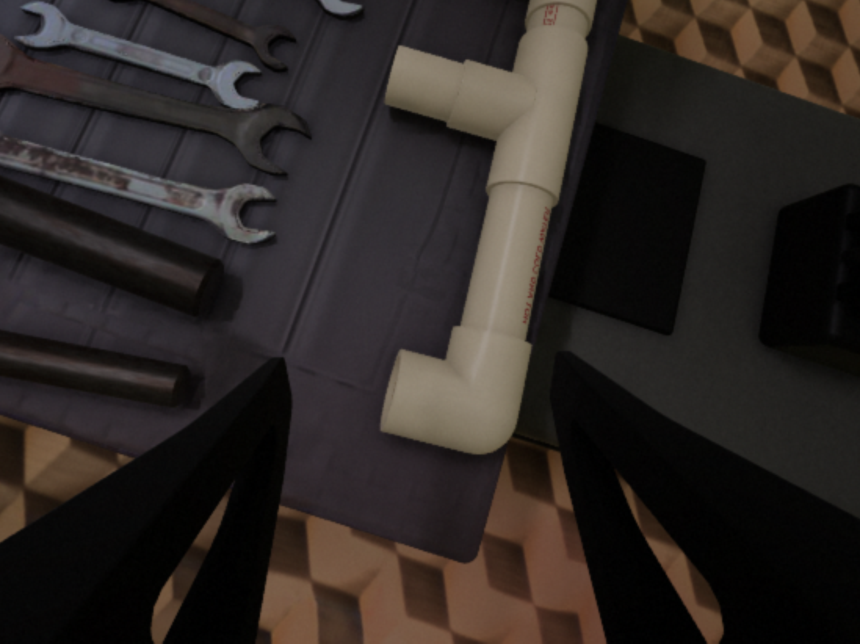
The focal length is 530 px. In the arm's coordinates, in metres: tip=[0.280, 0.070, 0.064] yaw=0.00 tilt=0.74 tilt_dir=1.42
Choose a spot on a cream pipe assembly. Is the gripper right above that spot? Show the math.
Cream pipe assembly: at (486, 406)
Spot straight below the gripper: (375, 370)
Offset right in the image ≈ 0.047 m
Offset up in the image ≈ -0.017 m
Image right, in the arm's axes = (cos(yaw), sin(yaw)) = (cos(0.00), sin(0.00)) = (1.000, 0.000)
Image up, in the arm's axes = (-sin(yaw), cos(yaw)) = (0.000, 1.000)
Move = offset right * image right + offset up * image up = 0.047 * (1.000, 0.000) + (-0.017) * (0.000, 1.000) = (0.047, -0.017) m
New position = tip + move = (0.280, 0.070) + (0.047, -0.017) = (0.327, 0.053) m
Length of the move = sqrt(0.047^2 + (-0.017)^2) = 0.050 m
Lined up (within 0.02 m)? 0.050 >= 0.02, so no
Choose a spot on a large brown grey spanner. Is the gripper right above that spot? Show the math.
Large brown grey spanner: at (259, 121)
Spot straight below the gripper: (375, 370)
Offset right in the image ≈ -0.062 m
Offset up in the image ≈ 0.134 m
Image right, in the arm's axes = (cos(yaw), sin(yaw)) = (cos(0.00), sin(0.00)) = (1.000, 0.000)
Image up, in the arm's axes = (-sin(yaw), cos(yaw)) = (0.000, 1.000)
Move = offset right * image right + offset up * image up = -0.062 * (1.000, 0.000) + 0.134 * (0.000, 1.000) = (-0.062, 0.134) m
New position = tip + move = (0.280, 0.070) + (-0.062, 0.134) = (0.218, 0.204) m
Length of the move = sqrt((-0.062)^2 + 0.134^2) = 0.148 m
Lined up (within 0.02 m)? 0.148 >= 0.02, so no
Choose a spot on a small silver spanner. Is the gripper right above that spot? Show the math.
Small silver spanner: at (94, 46)
Spot straight below the gripper: (375, 370)
Offset right in the image ≈ -0.149 m
Offset up in the image ≈ 0.175 m
Image right, in the arm's axes = (cos(yaw), sin(yaw)) = (cos(0.00), sin(0.00)) = (1.000, 0.000)
Image up, in the arm's axes = (-sin(yaw), cos(yaw)) = (0.000, 1.000)
Move = offset right * image right + offset up * image up = -0.149 * (1.000, 0.000) + 0.175 * (0.000, 1.000) = (-0.149, 0.175) m
New position = tip + move = (0.280, 0.070) + (-0.149, 0.175) = (0.131, 0.245) m
Length of the move = sqrt((-0.149)^2 + 0.175^2) = 0.230 m
Lined up (within 0.02 m)? 0.230 >= 0.02, so no
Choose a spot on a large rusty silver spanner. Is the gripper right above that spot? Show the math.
Large rusty silver spanner: at (223, 210)
Spot straight below the gripper: (375, 370)
Offset right in the image ≈ -0.079 m
Offset up in the image ≈ 0.084 m
Image right, in the arm's axes = (cos(yaw), sin(yaw)) = (cos(0.00), sin(0.00)) = (1.000, 0.000)
Image up, in the arm's axes = (-sin(yaw), cos(yaw)) = (0.000, 1.000)
Move = offset right * image right + offset up * image up = -0.079 * (1.000, 0.000) + 0.084 * (0.000, 1.000) = (-0.079, 0.084) m
New position = tip + move = (0.280, 0.070) + (-0.079, 0.084) = (0.201, 0.154) m
Length of the move = sqrt((-0.079)^2 + 0.084^2) = 0.115 m
Lined up (within 0.02 m)? 0.115 >= 0.02, so no
